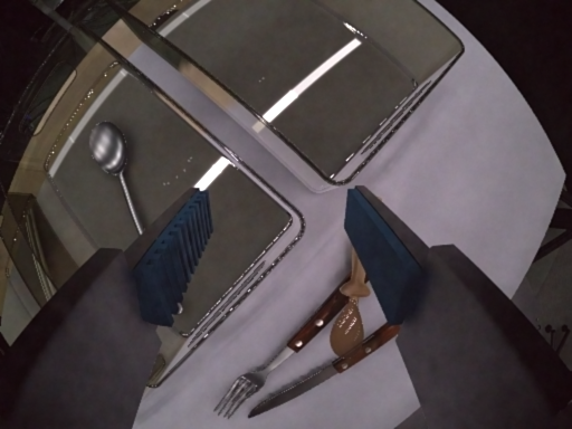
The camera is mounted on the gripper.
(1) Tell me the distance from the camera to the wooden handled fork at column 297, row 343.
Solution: It's 0.192 m away.
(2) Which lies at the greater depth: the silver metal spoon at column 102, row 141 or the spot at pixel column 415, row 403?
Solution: I'd go with the spot at pixel column 415, row 403.
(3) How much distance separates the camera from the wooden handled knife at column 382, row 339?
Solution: That's 0.195 m.
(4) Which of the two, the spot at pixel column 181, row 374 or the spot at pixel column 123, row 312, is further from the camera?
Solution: The spot at pixel column 181, row 374, I'd say.
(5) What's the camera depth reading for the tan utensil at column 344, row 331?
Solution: Around 0.184 m.
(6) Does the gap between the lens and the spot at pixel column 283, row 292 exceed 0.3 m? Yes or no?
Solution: No
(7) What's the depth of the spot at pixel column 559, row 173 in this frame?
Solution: Estimated at 0.204 m.
